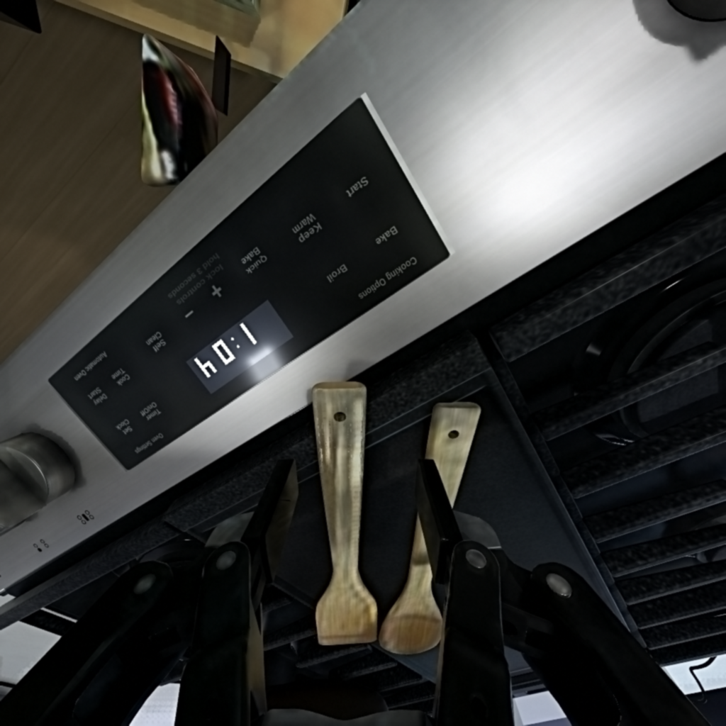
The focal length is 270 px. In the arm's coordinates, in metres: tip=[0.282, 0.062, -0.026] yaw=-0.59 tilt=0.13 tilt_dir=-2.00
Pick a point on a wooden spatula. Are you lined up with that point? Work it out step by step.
Wooden spatula: pixel (339, 452)
Spot straight below the gripper: (356, 435)
Offset right in the picture ≈ -0.010 m
Offset up in the picture ≈ -0.013 m
Picture right, in the arm's axes = (cos(yaw), sin(yaw)) = (cos(-0.59), sin(-0.59)) = (0.831, -0.556)
Picture up, in the arm's axes = (-sin(yaw), cos(yaw)) = (0.556, 0.831)
Move = offset right * picture right + offset up * picture up = -0.010 * (0.831, -0.556) + (-0.013) * (0.556, 0.831) = (-0.016, -0.005) m
Target = tip + move = (0.282, 0.062) + (-0.016, -0.005) = (0.266, 0.057) m
Distance to move = sqrt((-0.016)^2 + (-0.005)^2) = 0.017 m
Lined up (within 0.02 m)? 0.017 < 0.02, so yes
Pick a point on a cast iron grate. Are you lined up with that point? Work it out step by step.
Cast iron grate: pixel (145, 540)
Spot straight below the gripper: (356, 435)
Offset right in the picture ≈ -0.152 m
Offset up in the picture ≈ -0.099 m
Picture right, in the arm's axes = (cos(yaw), sin(yaw)) = (cos(-0.59), sin(-0.59)) = (0.831, -0.556)
Picture up, in the arm's axes = (-sin(yaw), cos(yaw)) = (0.556, 0.831)
Move = offset right * picture right + offset up * picture up = -0.152 * (0.831, -0.556) + (-0.099) * (0.556, 0.831) = (-0.181, 0.002) m
Target = tip + move = (0.282, 0.062) + (-0.181, 0.002) = (0.101, 0.064) m
Distance to move = sqrt((-0.181)^2 + 0.002^2) = 0.181 m
Lined up (within 0.02 m)? 0.181 >= 0.02, so no
